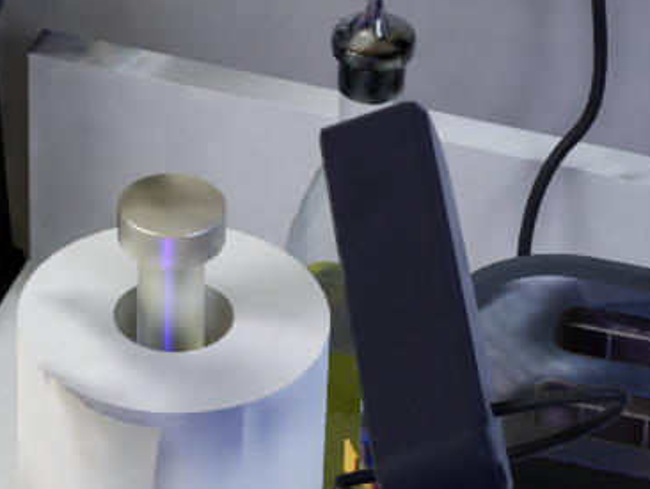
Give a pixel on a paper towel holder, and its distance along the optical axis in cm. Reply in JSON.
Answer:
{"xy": [169, 228], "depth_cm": 146.8}

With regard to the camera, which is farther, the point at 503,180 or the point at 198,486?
the point at 503,180

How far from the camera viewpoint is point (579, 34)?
190.2 centimetres

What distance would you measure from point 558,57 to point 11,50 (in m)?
0.25

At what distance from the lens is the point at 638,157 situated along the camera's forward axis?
1906 millimetres

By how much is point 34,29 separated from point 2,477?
212 mm

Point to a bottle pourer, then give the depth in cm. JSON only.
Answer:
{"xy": [380, 64], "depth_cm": 169.6}

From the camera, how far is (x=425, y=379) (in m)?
1.25

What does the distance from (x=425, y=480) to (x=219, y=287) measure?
0.30m

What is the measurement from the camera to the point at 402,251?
4.247 ft

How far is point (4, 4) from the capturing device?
198.8 centimetres

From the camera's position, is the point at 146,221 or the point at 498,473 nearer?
the point at 498,473

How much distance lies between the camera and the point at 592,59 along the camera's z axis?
1.91m

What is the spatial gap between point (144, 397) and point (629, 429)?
255 millimetres

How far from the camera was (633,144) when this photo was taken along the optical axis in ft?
6.32

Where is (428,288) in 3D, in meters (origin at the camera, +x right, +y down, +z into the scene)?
(0.029, 0.012, 1.277)

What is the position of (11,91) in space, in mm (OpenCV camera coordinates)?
(-139, -68, 2014)

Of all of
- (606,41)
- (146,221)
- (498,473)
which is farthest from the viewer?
(606,41)

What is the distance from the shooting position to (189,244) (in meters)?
1.47
